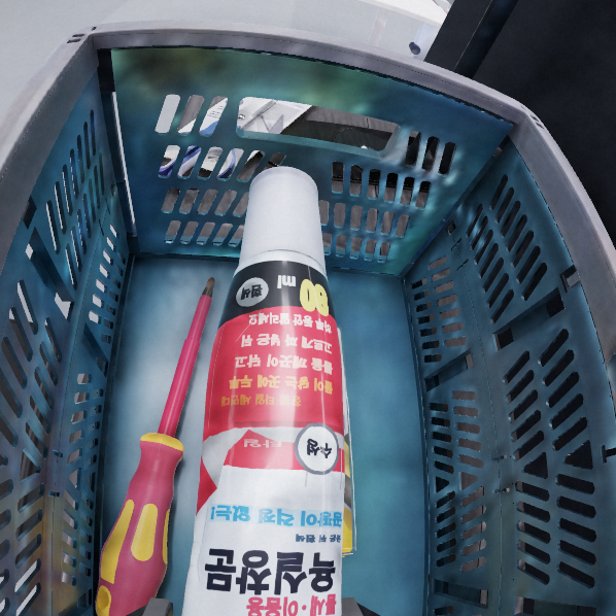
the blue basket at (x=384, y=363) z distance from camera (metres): 0.235
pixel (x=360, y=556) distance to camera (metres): 0.177
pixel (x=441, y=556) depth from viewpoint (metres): 0.171
